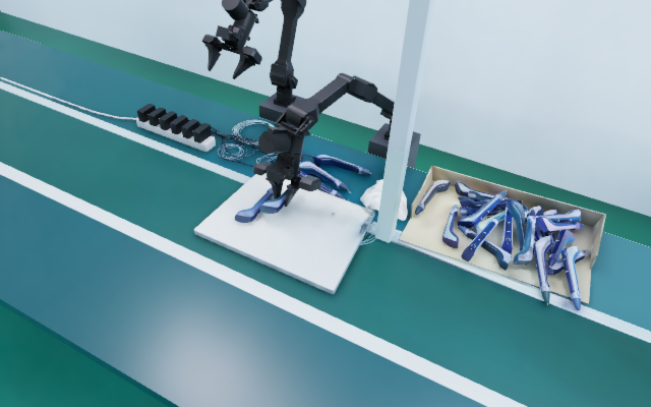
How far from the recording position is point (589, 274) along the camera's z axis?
134.8 cm

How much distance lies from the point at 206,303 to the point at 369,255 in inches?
17.18

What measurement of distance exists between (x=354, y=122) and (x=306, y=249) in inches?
81.90

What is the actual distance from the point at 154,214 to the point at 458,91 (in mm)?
1965

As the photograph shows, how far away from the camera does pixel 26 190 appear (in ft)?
4.97

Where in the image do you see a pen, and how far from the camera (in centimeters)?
[431, 191], 154.8 centimeters

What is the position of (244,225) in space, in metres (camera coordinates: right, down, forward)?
(-0.222, 0.060, 1.417)

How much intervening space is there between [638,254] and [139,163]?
58.74 inches

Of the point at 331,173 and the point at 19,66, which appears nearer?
the point at 331,173

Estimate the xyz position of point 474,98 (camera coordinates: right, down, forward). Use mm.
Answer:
(819, -579, 2832)

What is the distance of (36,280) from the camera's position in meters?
1.26

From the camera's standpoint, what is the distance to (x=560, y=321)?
1.23 meters

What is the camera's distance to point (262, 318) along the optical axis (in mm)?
1200

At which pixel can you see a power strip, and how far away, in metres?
[150, 121], 1.746 metres

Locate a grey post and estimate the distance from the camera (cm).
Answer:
[424, 17], 100.9 cm

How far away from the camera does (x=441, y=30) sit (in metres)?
2.71

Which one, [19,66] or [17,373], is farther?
[19,66]

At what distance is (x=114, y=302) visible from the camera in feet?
4.00

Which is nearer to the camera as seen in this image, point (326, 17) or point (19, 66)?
point (19, 66)

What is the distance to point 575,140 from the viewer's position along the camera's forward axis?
2.70 m
